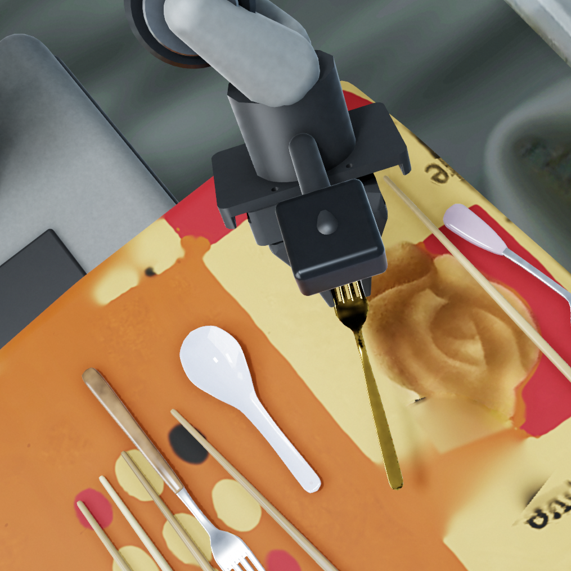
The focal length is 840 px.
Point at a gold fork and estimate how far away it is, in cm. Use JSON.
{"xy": [355, 312], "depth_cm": 51.4}
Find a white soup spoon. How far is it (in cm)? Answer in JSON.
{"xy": [210, 347], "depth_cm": 59.5}
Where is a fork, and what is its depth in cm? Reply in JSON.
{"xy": [224, 543], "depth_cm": 56.4}
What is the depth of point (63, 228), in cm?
103.3
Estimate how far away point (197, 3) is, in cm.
35.3
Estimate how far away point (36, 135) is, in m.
1.07
